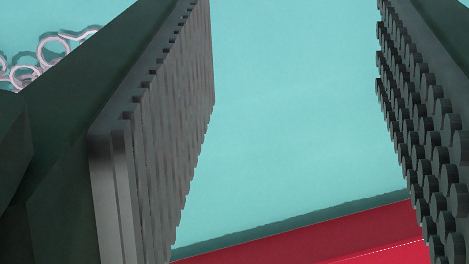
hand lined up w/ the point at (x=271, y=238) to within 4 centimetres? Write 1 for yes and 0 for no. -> 0
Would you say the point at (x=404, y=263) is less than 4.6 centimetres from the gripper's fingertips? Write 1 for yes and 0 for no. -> 0
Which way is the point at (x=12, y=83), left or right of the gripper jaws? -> left
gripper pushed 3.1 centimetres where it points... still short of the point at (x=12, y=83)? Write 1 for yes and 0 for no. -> 1
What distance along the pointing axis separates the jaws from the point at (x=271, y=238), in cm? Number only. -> 7.6
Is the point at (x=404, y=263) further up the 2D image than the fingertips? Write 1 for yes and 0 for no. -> 0
